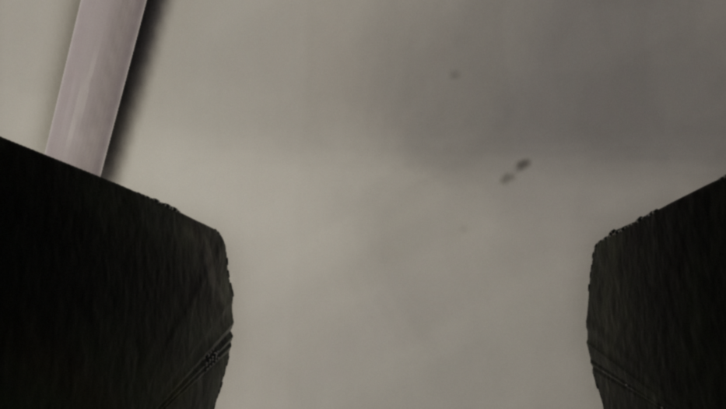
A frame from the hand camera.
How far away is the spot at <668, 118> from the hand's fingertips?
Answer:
around 65 millimetres
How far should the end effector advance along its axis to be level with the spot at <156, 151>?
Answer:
around 48 millimetres
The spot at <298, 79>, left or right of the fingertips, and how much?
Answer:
left by 15 millimetres
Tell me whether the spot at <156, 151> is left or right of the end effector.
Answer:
left
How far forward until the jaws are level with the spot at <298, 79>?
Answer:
around 51 millimetres
